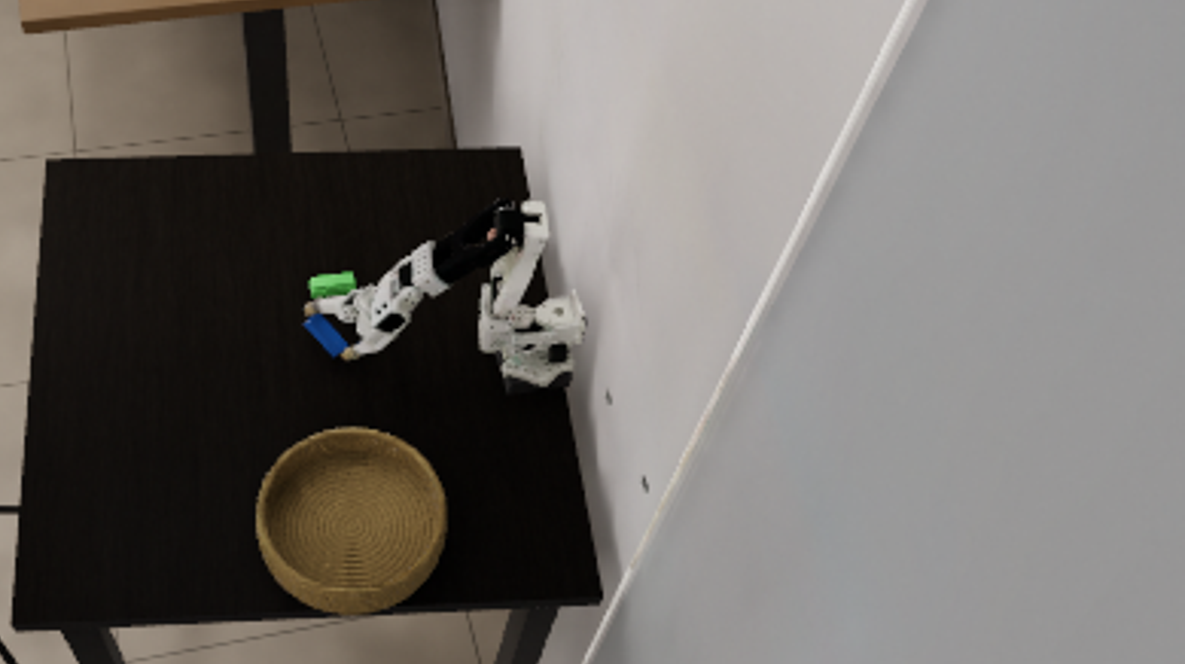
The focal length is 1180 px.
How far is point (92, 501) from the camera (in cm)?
133.2
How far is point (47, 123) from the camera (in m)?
2.673
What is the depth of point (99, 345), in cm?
144.9
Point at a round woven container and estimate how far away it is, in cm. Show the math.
Position in the image: (333, 510)
Endpoints: (256, 520), (447, 520)
Apparent span = 447 − 256 = 191 px
True span ≈ 20.5 cm
Distance = focal length × true span ÷ apparent span = 1180 × 20.5 ÷ 191 = 126.6 cm
